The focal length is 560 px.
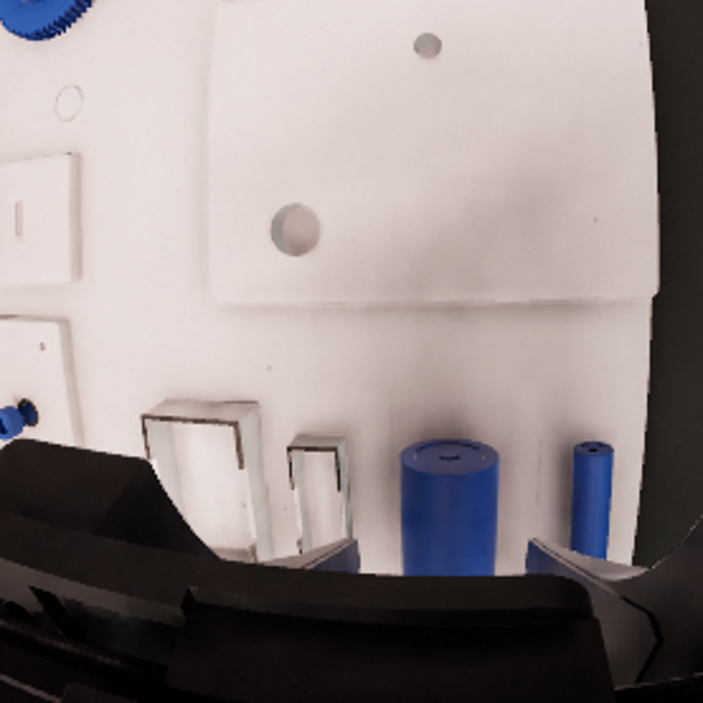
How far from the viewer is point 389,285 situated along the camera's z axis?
17.7cm

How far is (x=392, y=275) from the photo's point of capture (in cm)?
17.6

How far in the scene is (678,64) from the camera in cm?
16.2

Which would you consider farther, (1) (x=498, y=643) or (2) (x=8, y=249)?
(2) (x=8, y=249)

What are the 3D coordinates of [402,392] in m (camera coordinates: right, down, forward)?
(0.018, 0.014, 0.197)

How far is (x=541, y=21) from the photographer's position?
0.495 ft

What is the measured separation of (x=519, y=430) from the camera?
0.634 feet

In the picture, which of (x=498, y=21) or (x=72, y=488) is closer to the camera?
(x=72, y=488)

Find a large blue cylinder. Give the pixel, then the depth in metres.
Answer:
(463,493), 0.167 metres

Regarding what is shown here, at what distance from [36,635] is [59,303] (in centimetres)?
20.3

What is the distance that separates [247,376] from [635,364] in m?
0.140

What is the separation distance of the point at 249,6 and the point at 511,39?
0.296 feet

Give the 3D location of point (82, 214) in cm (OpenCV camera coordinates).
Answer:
(-11.0, -5.0, 20.6)

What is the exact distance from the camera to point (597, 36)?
0.148 metres

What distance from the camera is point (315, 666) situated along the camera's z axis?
3.4 cm

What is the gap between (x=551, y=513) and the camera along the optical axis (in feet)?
0.649

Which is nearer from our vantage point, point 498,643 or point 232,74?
point 498,643

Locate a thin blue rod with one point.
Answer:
(590,513)

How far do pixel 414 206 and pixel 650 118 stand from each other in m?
0.083
